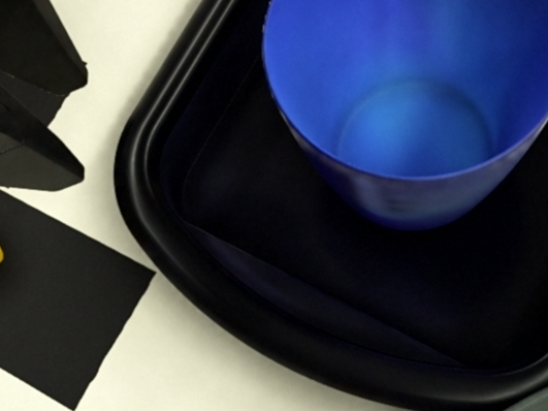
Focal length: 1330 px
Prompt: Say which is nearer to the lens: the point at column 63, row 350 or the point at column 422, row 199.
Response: point at column 422, row 199

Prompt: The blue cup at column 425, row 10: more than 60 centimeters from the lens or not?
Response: no

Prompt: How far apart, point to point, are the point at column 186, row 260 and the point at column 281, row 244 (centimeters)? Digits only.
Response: 4.0

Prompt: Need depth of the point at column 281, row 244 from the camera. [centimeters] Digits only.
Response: 41.1

